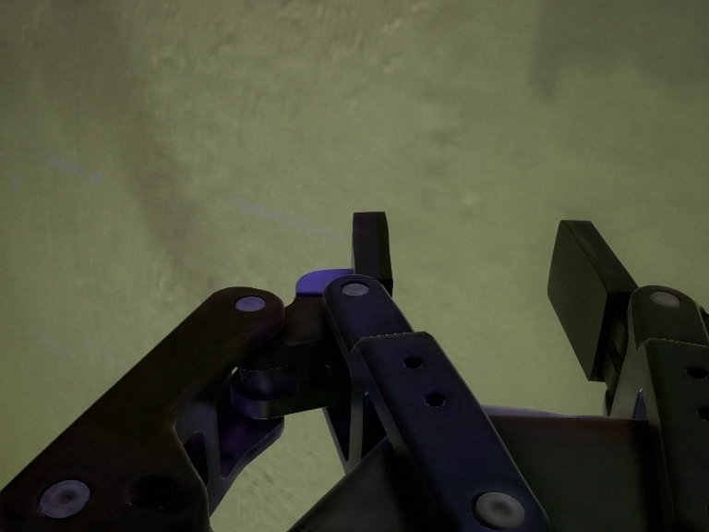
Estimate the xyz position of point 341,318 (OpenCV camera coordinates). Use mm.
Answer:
(-2, 9, 115)

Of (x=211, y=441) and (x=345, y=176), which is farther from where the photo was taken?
(x=345, y=176)

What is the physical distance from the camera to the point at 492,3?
0.22 metres

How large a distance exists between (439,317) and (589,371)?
0.443ft

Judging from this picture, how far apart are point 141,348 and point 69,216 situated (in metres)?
0.10

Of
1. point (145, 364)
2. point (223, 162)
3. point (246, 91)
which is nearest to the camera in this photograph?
point (145, 364)

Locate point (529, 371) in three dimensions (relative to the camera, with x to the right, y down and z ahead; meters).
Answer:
(0.064, 0.039, 0.256)

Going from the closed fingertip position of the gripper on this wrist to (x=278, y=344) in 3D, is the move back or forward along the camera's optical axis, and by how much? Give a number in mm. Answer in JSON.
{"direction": "back", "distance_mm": 54}

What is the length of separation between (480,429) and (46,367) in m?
0.60

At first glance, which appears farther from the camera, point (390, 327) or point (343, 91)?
point (343, 91)

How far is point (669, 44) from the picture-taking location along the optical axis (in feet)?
0.61

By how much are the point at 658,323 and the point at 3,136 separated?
1.645 feet

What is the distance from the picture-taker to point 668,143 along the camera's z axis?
0.20 m

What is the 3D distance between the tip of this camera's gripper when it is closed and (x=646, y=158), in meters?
0.07

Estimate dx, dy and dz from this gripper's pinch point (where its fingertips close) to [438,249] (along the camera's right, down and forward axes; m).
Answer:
(0.004, -0.003, 0.093)

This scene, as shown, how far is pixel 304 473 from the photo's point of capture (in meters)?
0.39

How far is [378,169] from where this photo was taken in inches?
10.70

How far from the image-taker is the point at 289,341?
120mm

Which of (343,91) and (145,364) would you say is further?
(343,91)

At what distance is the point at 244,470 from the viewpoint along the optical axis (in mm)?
433

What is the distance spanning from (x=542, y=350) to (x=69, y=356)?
437mm

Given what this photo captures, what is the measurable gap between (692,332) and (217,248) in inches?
11.14

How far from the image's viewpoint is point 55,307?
55.0cm

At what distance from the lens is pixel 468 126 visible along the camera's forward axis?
0.779 ft

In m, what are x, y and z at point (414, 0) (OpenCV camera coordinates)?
(0.020, -0.089, 0.235)

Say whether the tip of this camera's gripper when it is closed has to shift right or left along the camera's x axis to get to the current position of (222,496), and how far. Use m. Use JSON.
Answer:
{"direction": "left", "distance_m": 0.049}

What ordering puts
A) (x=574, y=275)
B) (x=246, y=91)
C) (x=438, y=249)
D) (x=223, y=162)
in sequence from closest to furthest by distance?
(x=574, y=275) < (x=438, y=249) < (x=246, y=91) < (x=223, y=162)
